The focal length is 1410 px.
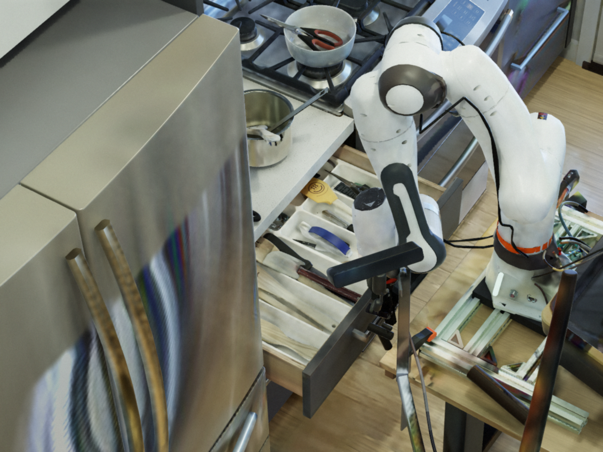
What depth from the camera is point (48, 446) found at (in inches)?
86.10

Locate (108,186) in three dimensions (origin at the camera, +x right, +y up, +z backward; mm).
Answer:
(-279, 57, -2031)

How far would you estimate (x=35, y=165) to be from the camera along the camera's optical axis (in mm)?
2065

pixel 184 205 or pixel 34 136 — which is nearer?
pixel 34 136

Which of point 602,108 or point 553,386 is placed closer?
point 553,386

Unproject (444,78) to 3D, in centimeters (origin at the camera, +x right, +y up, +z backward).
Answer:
(25.9, 26.6, -254.2)

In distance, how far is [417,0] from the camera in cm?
370.4

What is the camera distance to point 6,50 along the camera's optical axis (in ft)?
7.045

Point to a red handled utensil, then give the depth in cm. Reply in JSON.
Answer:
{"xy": [285, 266], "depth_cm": 318.0}

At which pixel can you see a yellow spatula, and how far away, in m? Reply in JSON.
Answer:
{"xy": [323, 192], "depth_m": 3.332}

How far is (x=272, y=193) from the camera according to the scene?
10.475 feet

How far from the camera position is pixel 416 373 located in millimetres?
2865

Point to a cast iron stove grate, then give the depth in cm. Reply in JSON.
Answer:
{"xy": [246, 63], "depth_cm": 343.7}

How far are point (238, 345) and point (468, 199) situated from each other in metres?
1.729

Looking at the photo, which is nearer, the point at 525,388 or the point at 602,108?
the point at 525,388

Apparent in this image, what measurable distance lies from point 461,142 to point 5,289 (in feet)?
7.510

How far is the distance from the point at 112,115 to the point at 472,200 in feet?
7.749

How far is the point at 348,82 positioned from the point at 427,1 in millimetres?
378

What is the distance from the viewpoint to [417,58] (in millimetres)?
2530

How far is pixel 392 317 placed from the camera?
9.939 feet
